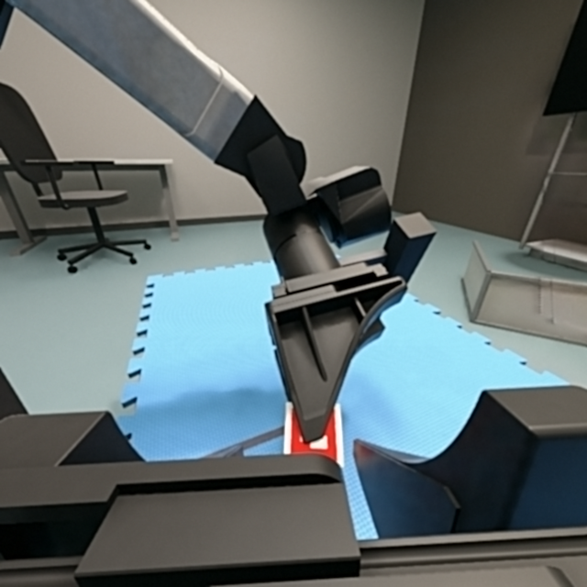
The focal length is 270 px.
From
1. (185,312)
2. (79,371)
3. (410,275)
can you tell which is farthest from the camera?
(79,371)

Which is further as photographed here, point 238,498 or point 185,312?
point 185,312

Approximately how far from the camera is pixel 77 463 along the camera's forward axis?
0.041 m

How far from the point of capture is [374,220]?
251mm

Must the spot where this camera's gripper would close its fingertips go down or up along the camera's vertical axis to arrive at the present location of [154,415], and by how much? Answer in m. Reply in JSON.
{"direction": "down", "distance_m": 0.066}

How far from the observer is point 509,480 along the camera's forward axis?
0.044 metres

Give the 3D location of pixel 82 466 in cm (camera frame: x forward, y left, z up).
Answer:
(3.6, 2.9, -2.3)

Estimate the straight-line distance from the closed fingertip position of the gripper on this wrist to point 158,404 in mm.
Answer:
274

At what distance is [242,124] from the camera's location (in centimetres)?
19.7

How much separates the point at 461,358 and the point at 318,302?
369mm

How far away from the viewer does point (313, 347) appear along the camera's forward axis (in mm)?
171

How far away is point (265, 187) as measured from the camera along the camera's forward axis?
0.213m

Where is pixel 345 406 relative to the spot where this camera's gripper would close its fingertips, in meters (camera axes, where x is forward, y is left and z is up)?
(0.197, -0.064, -0.061)

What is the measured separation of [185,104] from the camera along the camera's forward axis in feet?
0.628

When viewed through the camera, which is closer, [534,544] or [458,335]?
[534,544]

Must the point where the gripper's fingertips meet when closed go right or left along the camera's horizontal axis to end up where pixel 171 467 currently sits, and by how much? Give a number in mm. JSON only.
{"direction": "left", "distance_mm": 19}

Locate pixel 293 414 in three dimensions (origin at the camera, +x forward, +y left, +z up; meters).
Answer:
(0.159, 0.000, -0.072)

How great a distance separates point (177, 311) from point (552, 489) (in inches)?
23.27

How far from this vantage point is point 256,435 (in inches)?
12.00

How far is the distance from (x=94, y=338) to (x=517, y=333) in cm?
209.0

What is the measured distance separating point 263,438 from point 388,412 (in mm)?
157

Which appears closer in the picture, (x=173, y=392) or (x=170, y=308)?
(x=173, y=392)

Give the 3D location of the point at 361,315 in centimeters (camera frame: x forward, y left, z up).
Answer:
(18.0, -4.6, -1.5)

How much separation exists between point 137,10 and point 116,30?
1.8 centimetres

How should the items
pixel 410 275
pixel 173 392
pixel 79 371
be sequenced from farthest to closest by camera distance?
pixel 79 371 → pixel 173 392 → pixel 410 275

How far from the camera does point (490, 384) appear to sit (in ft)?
1.231

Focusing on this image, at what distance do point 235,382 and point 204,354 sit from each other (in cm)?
8.6
